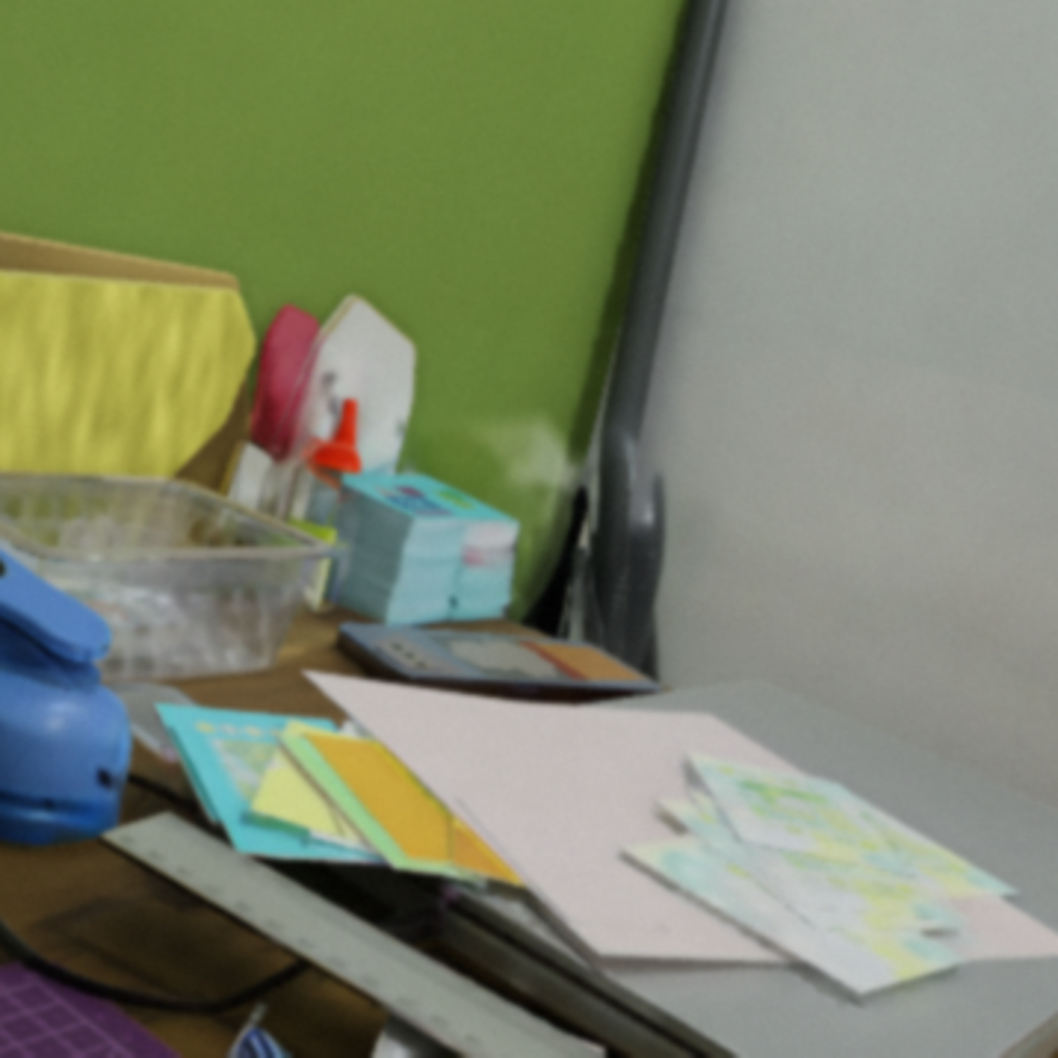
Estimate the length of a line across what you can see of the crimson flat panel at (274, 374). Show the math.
Physical size ~ 6.8 cm
Edges: (251, 431), (302, 310)
Apparent size = sqrt((302 - 251)**2 + (431 - 310)**2) = 131 px
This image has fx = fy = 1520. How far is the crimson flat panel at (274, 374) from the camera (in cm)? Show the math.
Distance = focal length * physical size / apparent size = 1520 * 6.8 / 131 = 78.9 cm
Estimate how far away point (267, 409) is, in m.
0.793
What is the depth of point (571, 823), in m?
0.510
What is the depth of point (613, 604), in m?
0.978
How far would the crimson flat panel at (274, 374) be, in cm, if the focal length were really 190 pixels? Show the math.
Distance = focal length * physical size / apparent size = 190 * 6.8 / 131 = 9.9 cm
